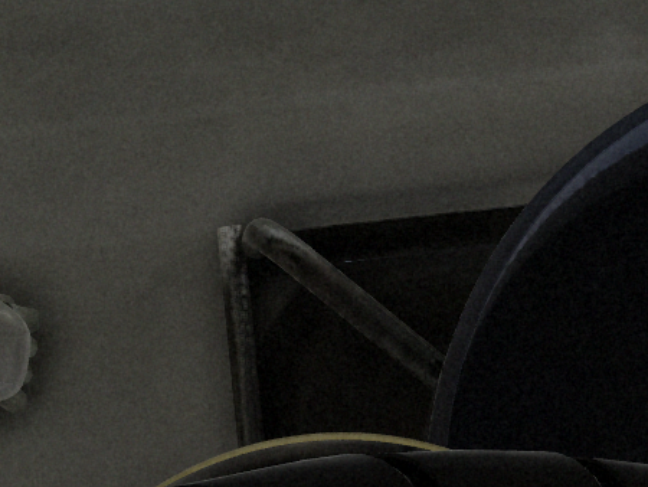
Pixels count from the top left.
camera depth of point (618, 396): 39.6 cm
point (642, 368) / the grate at (304, 260) distance: 8.1 cm
sensor-to-point (642, 368) distance: 39.7 cm
point (602, 143) distance from point (316, 271): 10.0 cm
3D dist point (618, 396) to point (578, 257): 3.3 cm
